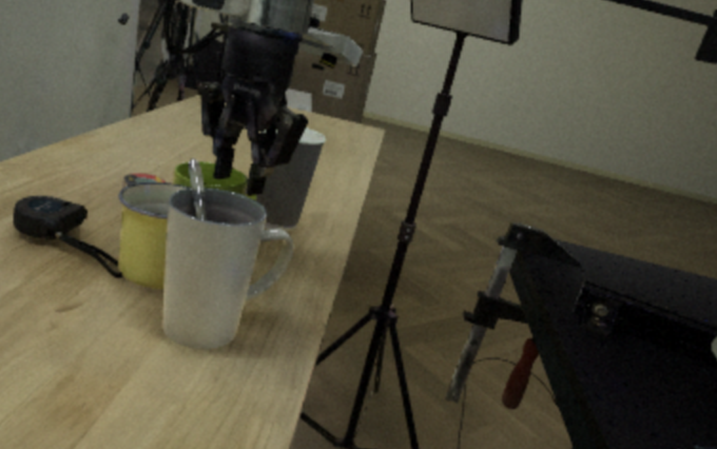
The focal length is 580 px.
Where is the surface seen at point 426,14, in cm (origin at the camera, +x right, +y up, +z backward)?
(12.6, 39.0, -108.0)

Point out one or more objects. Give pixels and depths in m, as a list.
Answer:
- tape measure (33, 217): 0.606 m
- tall mug (229, 242): 0.471 m

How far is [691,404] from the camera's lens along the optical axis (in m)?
0.463

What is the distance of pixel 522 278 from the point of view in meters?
0.674

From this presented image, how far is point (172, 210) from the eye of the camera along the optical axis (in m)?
0.471

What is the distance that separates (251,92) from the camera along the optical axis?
60.6 centimetres

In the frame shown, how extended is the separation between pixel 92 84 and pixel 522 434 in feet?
6.461

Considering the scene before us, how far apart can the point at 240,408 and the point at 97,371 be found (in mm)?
118

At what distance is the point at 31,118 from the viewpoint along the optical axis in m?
1.912

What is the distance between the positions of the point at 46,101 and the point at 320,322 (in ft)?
5.893

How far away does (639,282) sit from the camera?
702 mm

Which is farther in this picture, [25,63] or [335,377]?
[25,63]

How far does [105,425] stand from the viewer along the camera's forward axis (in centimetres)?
40.6

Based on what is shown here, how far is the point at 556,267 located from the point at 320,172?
1.849ft

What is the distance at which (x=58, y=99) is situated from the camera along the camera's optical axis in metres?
2.032

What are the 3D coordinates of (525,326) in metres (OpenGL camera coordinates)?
(0.643, -0.393, -2.253)

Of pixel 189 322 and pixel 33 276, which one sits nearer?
pixel 189 322
